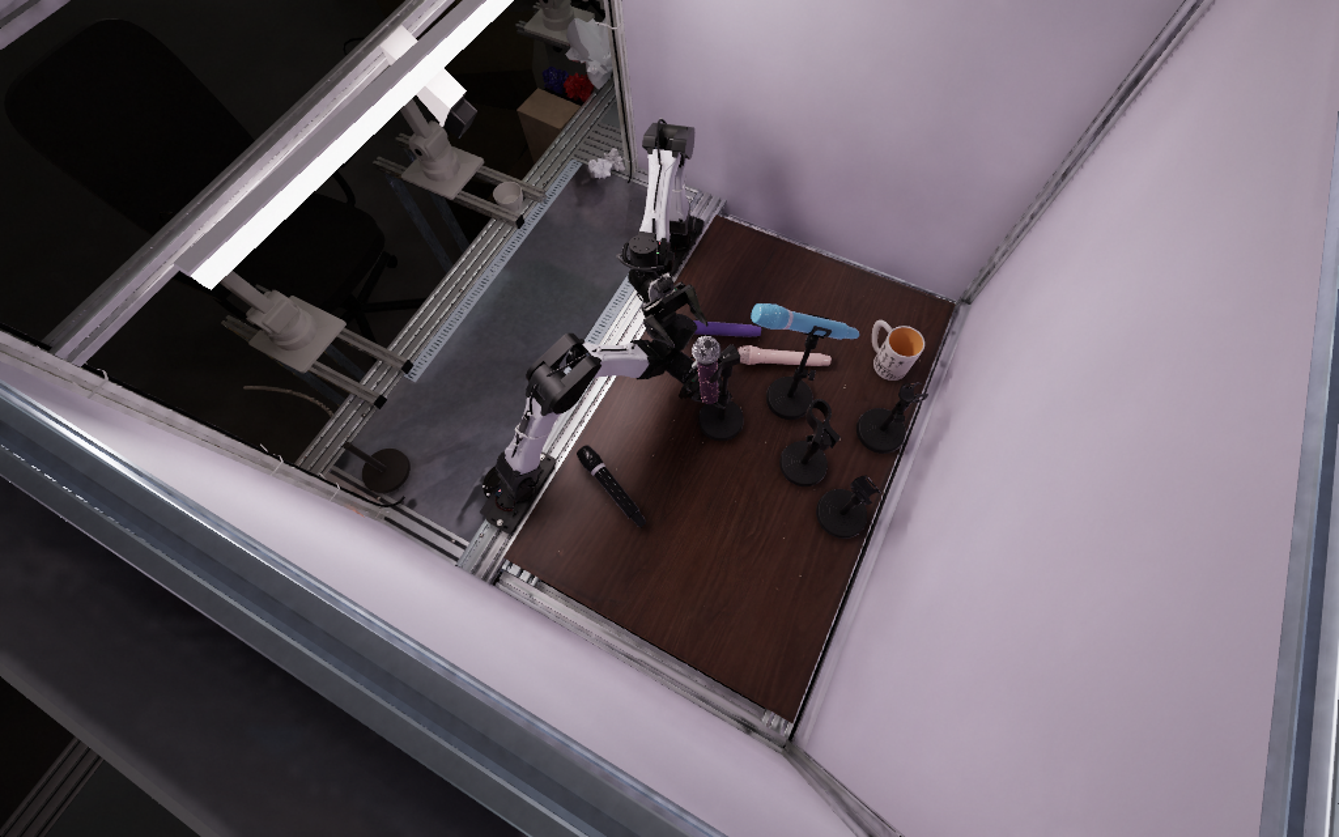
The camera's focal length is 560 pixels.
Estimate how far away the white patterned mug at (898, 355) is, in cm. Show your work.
Actual size: about 13.6 cm
Edge pixels: (898, 326), (898, 380)
Size in pixels = 380 - 326 = 54 px
Depth = focal length * actual size / size in pixels = 560 * 13.6 / 54 = 141.0 cm
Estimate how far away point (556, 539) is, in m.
1.282
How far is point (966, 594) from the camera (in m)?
0.713
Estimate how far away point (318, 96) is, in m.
0.766
